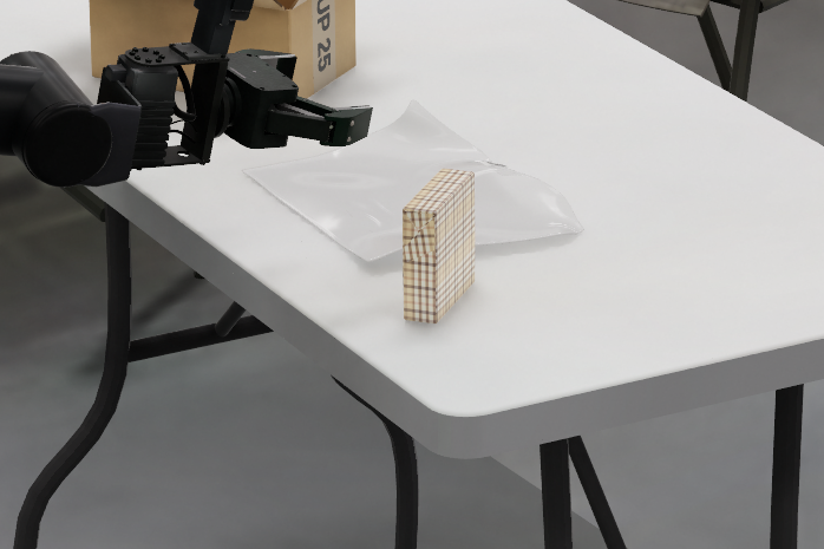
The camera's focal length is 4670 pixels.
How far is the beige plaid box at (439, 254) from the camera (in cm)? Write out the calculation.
Actual size ≈ 13.1 cm
Endpoints: (439, 171), (439, 319)
Size in the image = 319 − 171 = 148 px
Distance = focal length × actual size / size in the image = 4670 × 13.1 / 148 = 413.4 cm
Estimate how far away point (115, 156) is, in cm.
381.8
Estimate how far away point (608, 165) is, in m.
4.26
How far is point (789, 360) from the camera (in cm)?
388.1
